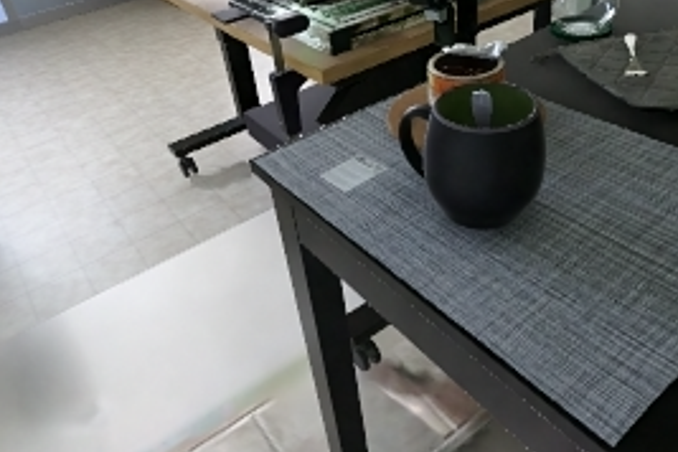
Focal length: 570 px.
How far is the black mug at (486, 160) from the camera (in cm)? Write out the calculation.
True span ≈ 12.7 cm
Opposite edges: (451, 89), (515, 218)
Span in pixels = √((515 - 451)² + (218 - 89)²) = 144 px
Depth = focal length · true span / span in pixels = 570 · 12.7 / 144 = 50.3 cm
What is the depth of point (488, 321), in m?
0.432
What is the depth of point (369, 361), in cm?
126.4
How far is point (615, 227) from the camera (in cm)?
50.1
